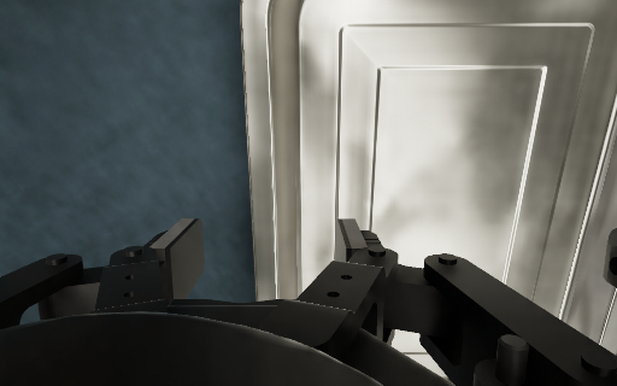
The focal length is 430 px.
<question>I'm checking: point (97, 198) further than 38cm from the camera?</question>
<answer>No.</answer>
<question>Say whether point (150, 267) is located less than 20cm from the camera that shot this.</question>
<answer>Yes.</answer>
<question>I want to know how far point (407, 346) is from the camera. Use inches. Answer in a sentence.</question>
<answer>Relative to the camera, point (407, 346) sits at a depth of 9.7in.</answer>
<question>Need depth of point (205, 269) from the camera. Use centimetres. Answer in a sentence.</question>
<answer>The estimated depth of point (205, 269) from the camera is 23.1cm.</answer>
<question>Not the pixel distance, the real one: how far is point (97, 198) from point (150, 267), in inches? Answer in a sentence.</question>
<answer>From point (97, 198) to point (150, 267) it is 5.5in.</answer>
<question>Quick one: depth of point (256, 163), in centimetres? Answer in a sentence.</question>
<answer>The z-distance from the camera to point (256, 163) is 18.9cm.</answer>
